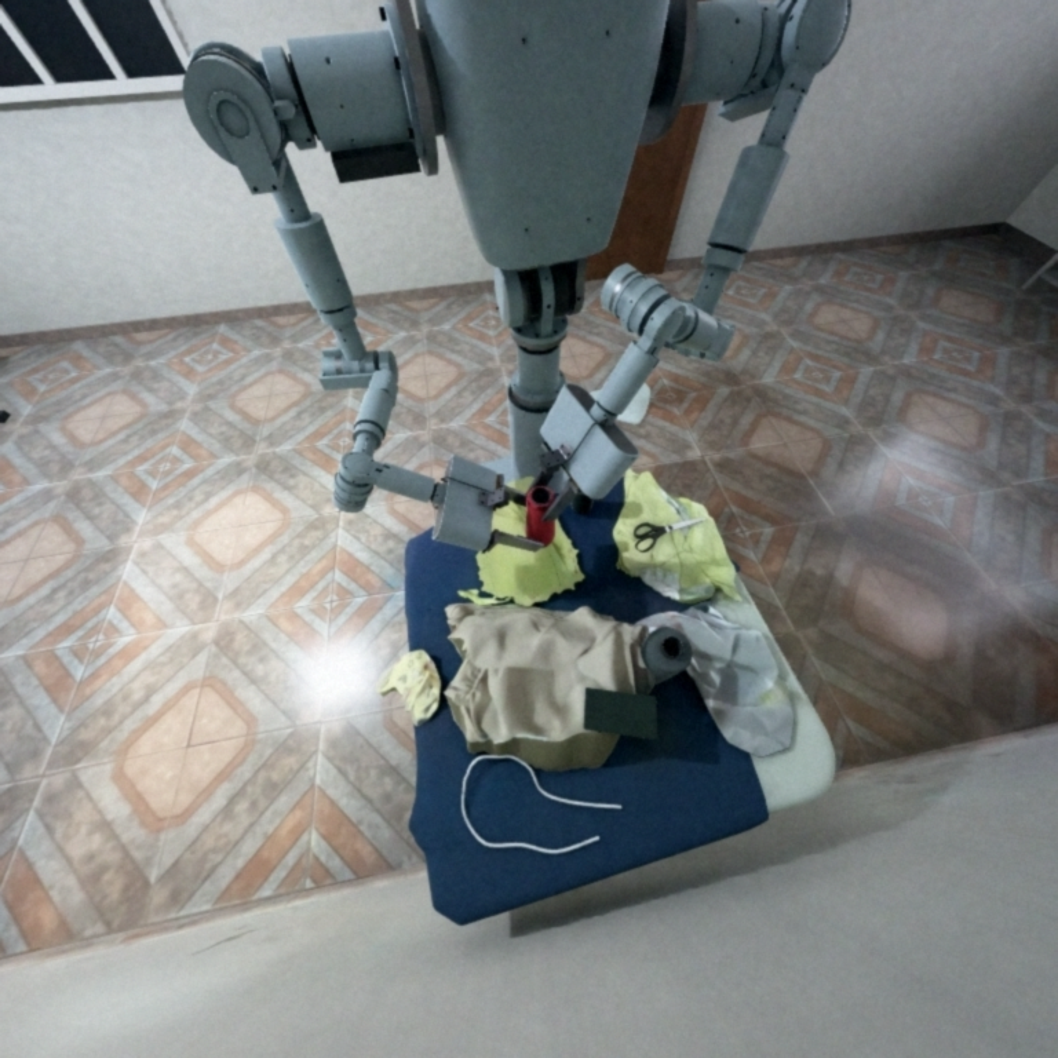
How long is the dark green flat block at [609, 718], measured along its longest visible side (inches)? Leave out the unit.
4.5
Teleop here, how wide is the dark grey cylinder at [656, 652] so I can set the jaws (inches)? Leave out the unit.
3.1
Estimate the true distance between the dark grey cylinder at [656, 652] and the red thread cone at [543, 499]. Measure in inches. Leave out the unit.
12.2
